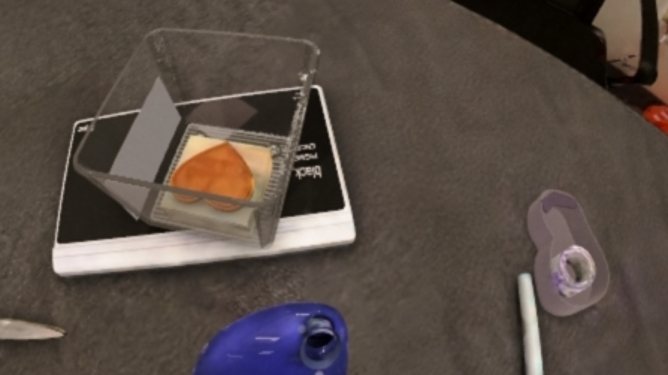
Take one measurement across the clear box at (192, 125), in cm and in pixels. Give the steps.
Actual size ≈ 11.1 cm
Edges: (167, 228), (215, 31)
Size in the image = √((215 - 167)² + (228 - 31)²) = 203 px
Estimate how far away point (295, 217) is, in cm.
24.3
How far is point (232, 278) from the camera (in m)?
0.241
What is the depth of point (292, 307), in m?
0.066
